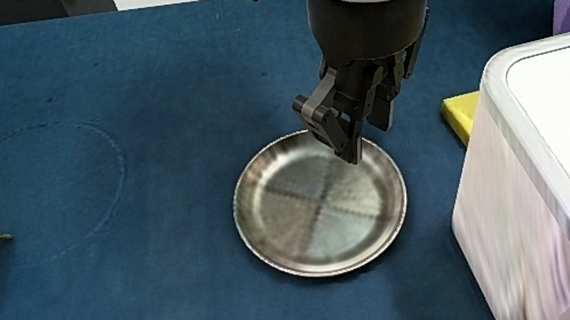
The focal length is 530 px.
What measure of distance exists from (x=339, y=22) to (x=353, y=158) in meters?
0.145

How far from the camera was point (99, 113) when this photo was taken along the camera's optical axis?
52.8cm

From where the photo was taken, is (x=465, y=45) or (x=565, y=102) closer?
(x=565, y=102)

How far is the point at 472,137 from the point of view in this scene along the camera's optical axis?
12.29 inches

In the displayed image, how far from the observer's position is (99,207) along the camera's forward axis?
462mm

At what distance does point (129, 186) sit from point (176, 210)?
0.053 meters

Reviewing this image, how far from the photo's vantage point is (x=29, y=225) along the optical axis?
1.508ft

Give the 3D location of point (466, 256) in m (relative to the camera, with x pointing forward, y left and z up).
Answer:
(0.382, -0.134, -0.072)

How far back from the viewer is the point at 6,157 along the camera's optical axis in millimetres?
509

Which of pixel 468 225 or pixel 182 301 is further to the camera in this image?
pixel 182 301

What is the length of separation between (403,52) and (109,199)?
0.277 metres

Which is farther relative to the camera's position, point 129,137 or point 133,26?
point 133,26

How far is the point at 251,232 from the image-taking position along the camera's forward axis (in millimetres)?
422

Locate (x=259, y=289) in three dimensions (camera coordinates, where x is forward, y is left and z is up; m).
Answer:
(0.400, 0.019, -0.098)

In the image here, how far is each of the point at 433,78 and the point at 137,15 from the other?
1.108ft

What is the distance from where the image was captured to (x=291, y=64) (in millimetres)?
539

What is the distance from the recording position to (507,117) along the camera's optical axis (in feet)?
0.848

